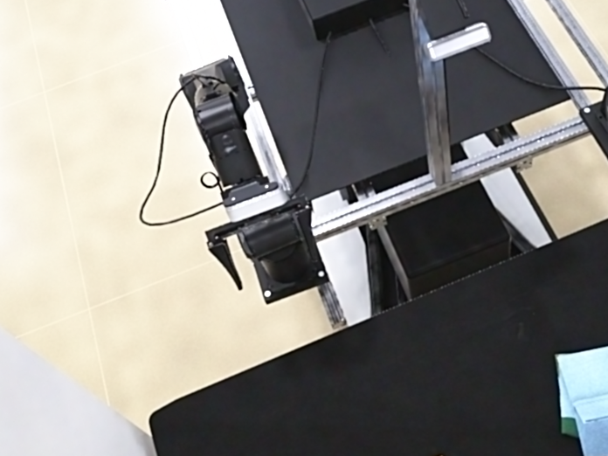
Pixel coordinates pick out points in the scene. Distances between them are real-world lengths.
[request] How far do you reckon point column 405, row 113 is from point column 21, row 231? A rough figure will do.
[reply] 1.4 m
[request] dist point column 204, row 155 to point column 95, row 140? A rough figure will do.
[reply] 0.4 m
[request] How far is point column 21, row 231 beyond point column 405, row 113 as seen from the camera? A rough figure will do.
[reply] 0.9 m
